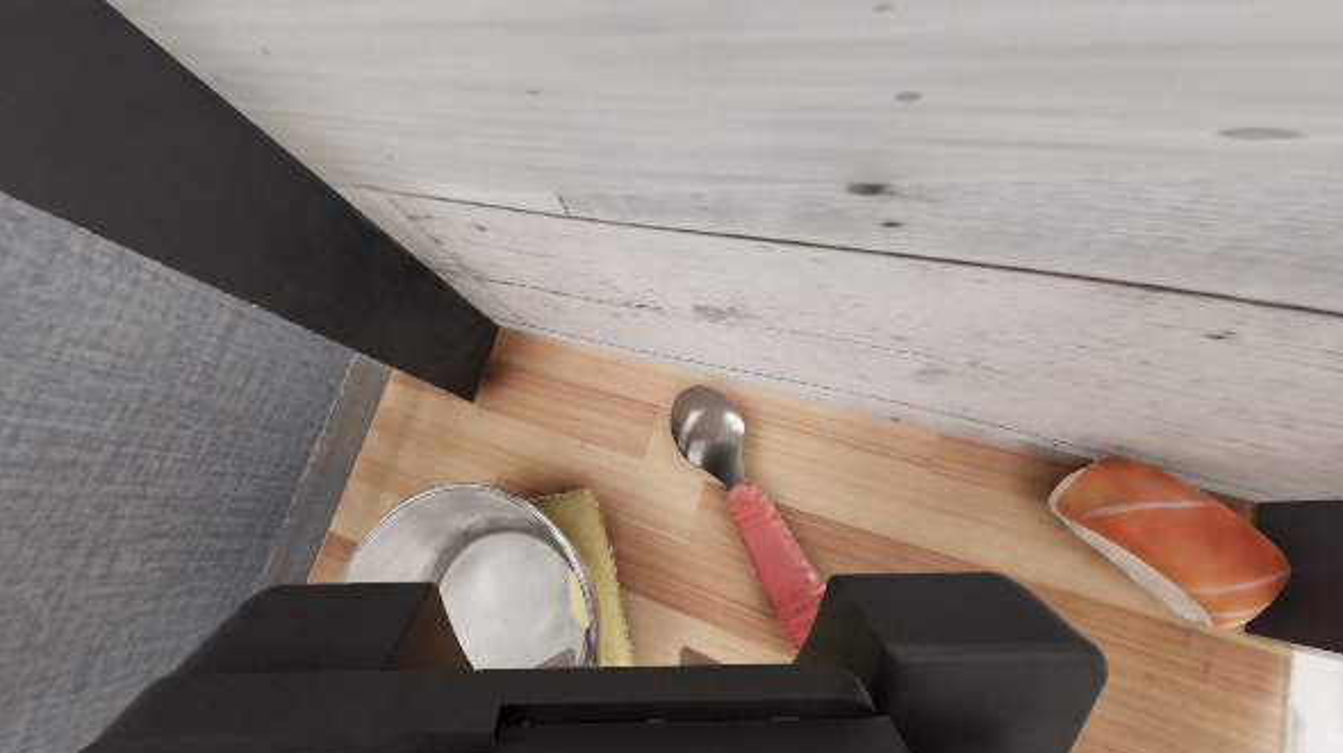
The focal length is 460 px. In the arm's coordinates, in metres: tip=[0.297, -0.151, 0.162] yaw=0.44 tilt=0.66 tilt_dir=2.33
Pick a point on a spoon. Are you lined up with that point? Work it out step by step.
Spoon: at (713, 437)
Where the gripper would land if it went straight down: (660, 617)
Offset right in the image ≈ 0.030 m
Offset up in the image ≈ 0.079 m
Image right, in the arm's axes = (cos(yaw), sin(yaw)) = (cos(0.44), sin(0.44)) = (0.905, 0.426)
Image up, in the arm's axes = (-sin(yaw), cos(yaw)) = (-0.426, 0.905)
Move = offset right × image right + offset up × image up = 0.030 × (0.905, 0.426) + 0.079 × (-0.426, 0.905) = (-0.007, 0.084) m
Goal = tip + move = (0.297, -0.151) + (-0.007, 0.084) = (0.290, -0.067) m
Length of the move = √((-0.007)² + 0.084²) = 0.084 m
Lined up (within 0.02 m)? 0.084 ≥ 0.02, so no
